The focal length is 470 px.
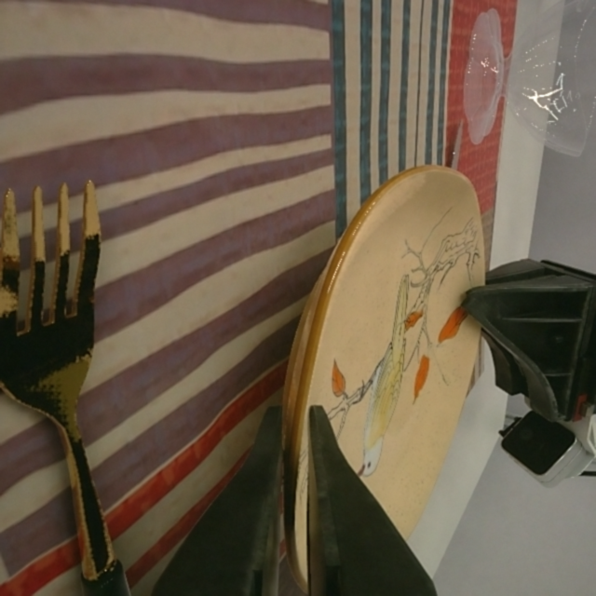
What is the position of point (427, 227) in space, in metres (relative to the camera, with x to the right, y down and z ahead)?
(0.065, -0.035, 0.237)

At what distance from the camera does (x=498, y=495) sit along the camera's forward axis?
2.455ft

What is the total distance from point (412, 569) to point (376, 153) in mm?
196

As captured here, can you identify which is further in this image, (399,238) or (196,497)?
(399,238)

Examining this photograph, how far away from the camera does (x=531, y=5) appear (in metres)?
0.474

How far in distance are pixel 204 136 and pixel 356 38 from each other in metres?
0.105

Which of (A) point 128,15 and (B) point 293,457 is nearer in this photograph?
(A) point 128,15

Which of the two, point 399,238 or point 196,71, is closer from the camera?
point 196,71

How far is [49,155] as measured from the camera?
11.0 centimetres

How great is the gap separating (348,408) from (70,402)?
12.6cm

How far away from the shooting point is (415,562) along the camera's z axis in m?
0.107

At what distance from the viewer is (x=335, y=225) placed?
0.224 metres

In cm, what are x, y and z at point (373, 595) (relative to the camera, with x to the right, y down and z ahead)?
(1.6, 6.2, 9.9)

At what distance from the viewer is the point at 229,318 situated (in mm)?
172

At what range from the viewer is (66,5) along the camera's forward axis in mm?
107

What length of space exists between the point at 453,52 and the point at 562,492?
71.8 centimetres

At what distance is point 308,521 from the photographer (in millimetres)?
157
